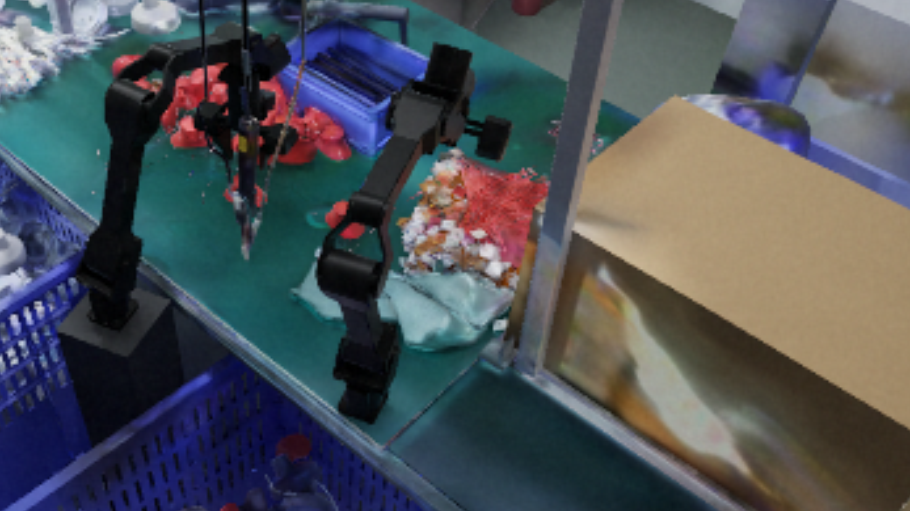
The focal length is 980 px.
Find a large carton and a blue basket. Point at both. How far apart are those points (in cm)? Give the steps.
Large carton: pixel (722, 360), depth: about 132.7 cm
Blue basket: pixel (14, 473), depth: about 219.5 cm
Offset in the image plane: about 128.0 cm
Depth offset = 219.5 - 132.7 = 86.8 cm
Total distance = sqrt(offset in the image plane^2 + depth offset^2) = sqrt(128.0^2 + 86.8^2) = 154.7 cm
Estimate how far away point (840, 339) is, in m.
1.267
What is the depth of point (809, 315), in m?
1.292
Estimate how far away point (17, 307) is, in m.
1.889
